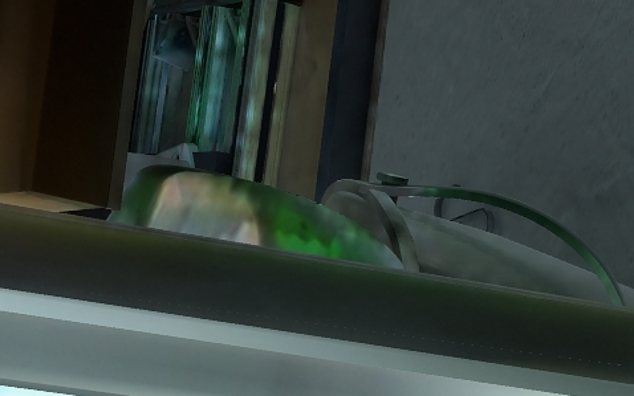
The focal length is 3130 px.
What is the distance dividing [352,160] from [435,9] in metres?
0.218

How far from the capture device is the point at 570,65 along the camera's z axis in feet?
6.446

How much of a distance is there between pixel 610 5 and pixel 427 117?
0.213 metres

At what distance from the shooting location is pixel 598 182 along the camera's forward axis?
1917 mm

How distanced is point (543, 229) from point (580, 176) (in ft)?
0.156

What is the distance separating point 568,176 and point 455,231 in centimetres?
21.5

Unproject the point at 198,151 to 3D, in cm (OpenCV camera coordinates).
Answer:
(-10.1, -4.0, 267.9)

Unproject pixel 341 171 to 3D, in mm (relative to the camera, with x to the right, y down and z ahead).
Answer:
(18, -19, 2302)

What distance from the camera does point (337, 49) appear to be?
7.594ft

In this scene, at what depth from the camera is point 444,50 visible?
2.102 m

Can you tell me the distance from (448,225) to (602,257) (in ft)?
0.573

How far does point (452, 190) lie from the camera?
1.729 m

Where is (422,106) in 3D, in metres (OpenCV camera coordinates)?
(0.071, -0.062, 2.116)

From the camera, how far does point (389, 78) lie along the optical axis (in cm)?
216.1

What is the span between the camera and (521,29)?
2.022m

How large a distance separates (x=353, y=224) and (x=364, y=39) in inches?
28.20

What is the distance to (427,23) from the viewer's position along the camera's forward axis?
83.76 inches

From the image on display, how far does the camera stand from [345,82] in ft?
7.568
